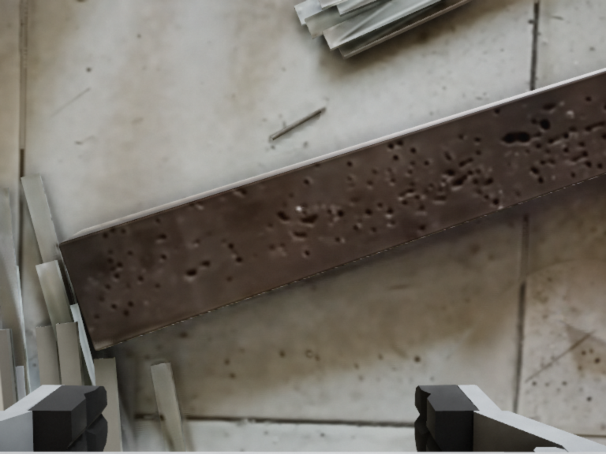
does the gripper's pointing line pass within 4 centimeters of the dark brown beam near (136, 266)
No
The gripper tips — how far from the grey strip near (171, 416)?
18.3 centimeters
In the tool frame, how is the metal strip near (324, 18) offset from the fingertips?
Right 2.3 centimeters, up 16.3 centimeters and forward 15.3 centimeters
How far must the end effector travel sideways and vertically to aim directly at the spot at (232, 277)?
Left 2.7 centimeters and up 1.5 centimeters
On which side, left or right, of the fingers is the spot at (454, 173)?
Right
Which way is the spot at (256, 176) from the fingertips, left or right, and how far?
Left 1.7 centimeters
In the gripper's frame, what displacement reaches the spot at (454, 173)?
Right 9.1 centimeters, up 7.1 centimeters and forward 12.6 centimeters
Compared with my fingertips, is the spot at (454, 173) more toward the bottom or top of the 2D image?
Top
